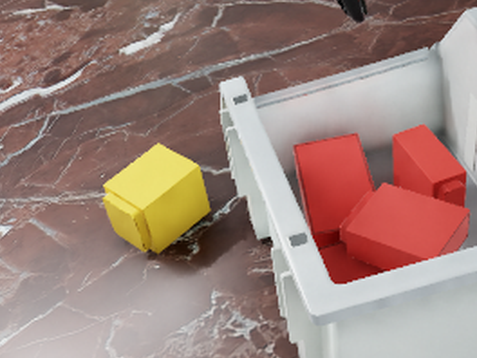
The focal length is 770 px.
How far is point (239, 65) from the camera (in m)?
0.49
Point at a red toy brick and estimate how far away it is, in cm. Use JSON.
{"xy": [394, 235], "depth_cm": 30.9}
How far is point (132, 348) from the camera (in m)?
0.36
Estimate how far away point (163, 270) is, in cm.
38.6
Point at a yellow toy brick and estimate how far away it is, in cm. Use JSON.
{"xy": [147, 212], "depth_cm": 37.4}
